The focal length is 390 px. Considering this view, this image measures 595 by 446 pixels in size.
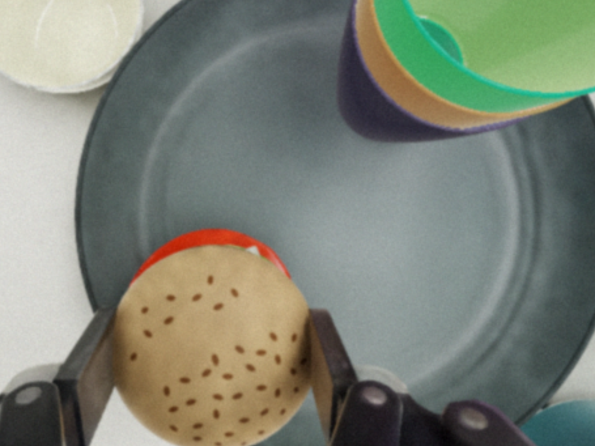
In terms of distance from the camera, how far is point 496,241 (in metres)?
0.228

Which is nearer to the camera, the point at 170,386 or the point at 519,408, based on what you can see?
the point at 170,386

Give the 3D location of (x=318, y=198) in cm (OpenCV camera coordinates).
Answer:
(1.0, -1.4, 21.4)

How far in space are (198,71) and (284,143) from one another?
0.061 metres

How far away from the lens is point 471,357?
0.726 ft

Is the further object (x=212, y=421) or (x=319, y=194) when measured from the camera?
(x=319, y=194)

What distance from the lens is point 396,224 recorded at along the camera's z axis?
0.723 ft

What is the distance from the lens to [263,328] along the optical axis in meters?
0.115

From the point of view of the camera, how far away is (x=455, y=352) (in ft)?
0.730

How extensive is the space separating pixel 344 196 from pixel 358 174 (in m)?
0.014

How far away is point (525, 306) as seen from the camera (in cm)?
22.2

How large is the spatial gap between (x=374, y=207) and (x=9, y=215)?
0.659 ft

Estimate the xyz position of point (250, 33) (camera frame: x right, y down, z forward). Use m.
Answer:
(-0.027, -0.103, 0.206)

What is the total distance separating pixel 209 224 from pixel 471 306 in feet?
0.481

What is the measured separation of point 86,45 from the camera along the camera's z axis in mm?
198

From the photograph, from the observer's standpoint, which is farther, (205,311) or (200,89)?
(200,89)

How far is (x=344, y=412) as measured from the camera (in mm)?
84
